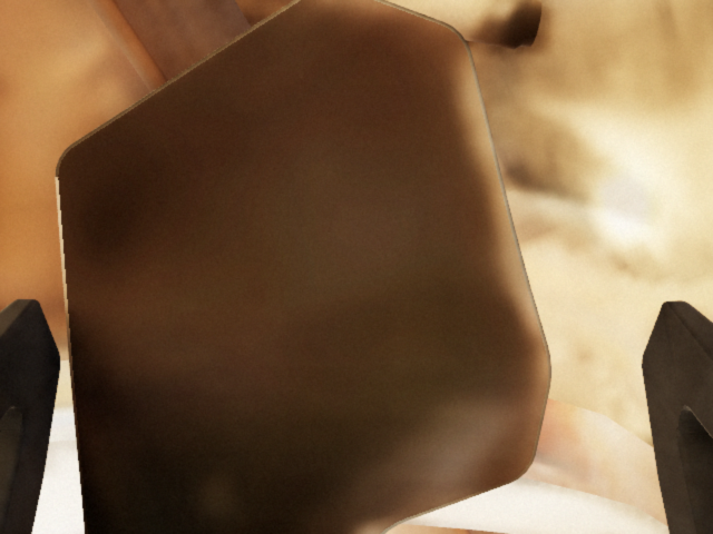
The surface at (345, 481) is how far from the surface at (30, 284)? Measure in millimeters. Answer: ~65 millimeters
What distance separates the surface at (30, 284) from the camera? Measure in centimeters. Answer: ~14.0 centimeters
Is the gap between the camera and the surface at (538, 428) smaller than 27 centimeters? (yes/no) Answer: yes
